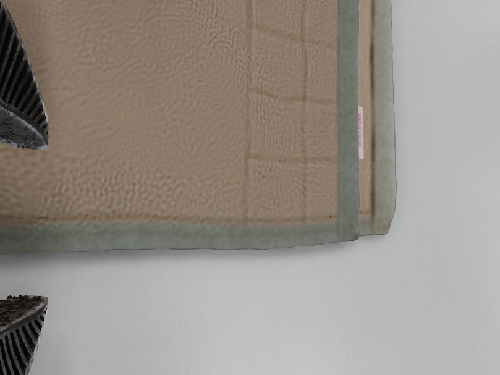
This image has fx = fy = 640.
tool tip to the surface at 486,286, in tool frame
right 19 cm, down 4 cm, forward 24 cm

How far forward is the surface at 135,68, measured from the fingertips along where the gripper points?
around 5 cm

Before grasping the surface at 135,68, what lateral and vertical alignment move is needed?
right 1 cm, up 6 cm

